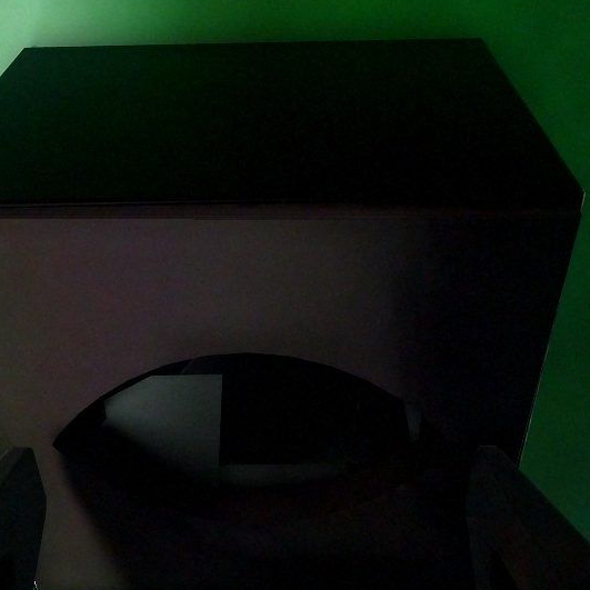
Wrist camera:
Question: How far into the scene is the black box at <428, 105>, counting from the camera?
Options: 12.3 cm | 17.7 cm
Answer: 12.3 cm

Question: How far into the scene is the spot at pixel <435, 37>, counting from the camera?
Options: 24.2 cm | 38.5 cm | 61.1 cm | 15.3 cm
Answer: 15.3 cm

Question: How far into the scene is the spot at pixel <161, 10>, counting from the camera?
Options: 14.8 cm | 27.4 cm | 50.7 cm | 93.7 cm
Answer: 14.8 cm

